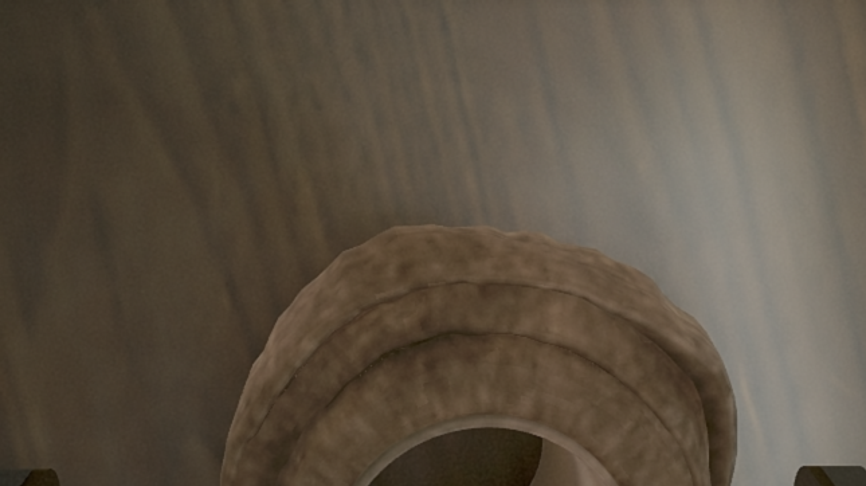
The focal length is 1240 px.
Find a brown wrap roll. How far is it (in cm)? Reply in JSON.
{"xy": [343, 400], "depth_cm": 13.1}
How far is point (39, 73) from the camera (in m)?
0.199
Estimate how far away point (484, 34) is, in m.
0.206
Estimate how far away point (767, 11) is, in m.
0.210
